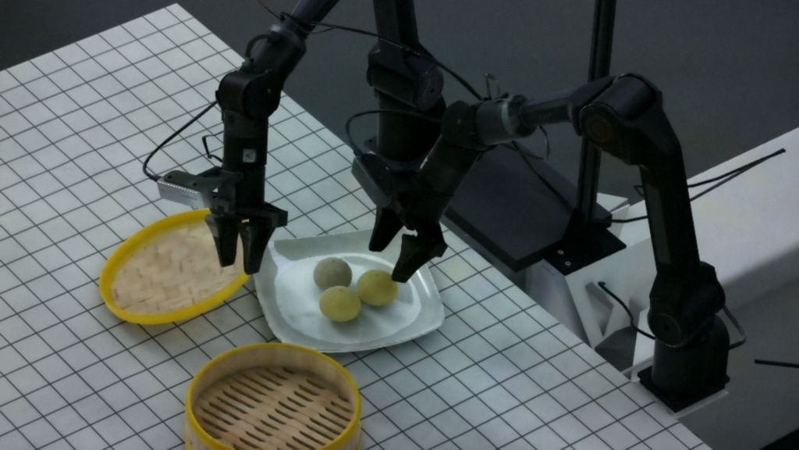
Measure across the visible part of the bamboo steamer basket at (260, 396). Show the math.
Real size ≈ 21.8 cm
Endpoints: (185, 396), (359, 396)
Size in the image = 359 - 185 = 174 px
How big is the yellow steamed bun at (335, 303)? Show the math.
Real size ≈ 5.4 cm
Endpoints: (319, 303), (360, 303)
Size in the image = 360 - 319 = 41 px
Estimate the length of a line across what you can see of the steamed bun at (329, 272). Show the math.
Real size ≈ 5.2 cm
Endpoints: (312, 275), (351, 270)
Size in the image = sqrt((351 - 312)^2 + (275 - 270)^2) = 39 px
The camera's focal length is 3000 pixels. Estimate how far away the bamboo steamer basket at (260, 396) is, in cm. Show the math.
Distance from the camera = focal length * real size / size in the image = 3000 * 21.8 / 174 = 375.9 cm
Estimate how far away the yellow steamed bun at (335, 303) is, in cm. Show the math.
Distance from the camera = focal length * real size / size in the image = 3000 * 5.4 / 41 = 395.1 cm
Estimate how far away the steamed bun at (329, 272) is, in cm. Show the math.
Distance from the camera = focal length * real size / size in the image = 3000 * 5.2 / 39 = 400.0 cm
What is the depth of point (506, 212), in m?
4.143
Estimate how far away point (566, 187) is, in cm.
419.2
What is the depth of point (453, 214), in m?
4.146
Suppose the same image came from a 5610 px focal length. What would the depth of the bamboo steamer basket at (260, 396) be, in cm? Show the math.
Distance from the camera = focal length * real size / size in the image = 5610 * 21.8 / 174 = 702.9 cm
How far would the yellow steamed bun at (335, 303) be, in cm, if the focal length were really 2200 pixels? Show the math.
Distance from the camera = focal length * real size / size in the image = 2200 * 5.4 / 41 = 289.8 cm
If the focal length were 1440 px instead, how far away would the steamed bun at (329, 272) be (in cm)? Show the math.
Distance from the camera = focal length * real size / size in the image = 1440 * 5.2 / 39 = 192.0 cm
